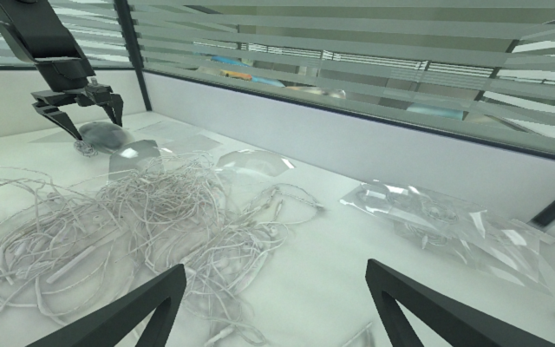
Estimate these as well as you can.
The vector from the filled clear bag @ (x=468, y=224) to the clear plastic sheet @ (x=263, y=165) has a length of thirty-two centimetres.
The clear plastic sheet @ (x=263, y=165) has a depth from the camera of thirty-eight centimetres.
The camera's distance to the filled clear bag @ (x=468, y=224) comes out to twenty-four centimetres.
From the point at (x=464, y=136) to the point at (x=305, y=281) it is thirty-three centimetres.
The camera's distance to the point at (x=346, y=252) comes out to twenty-four centimetres.
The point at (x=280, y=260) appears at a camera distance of twenty-three centimetres.
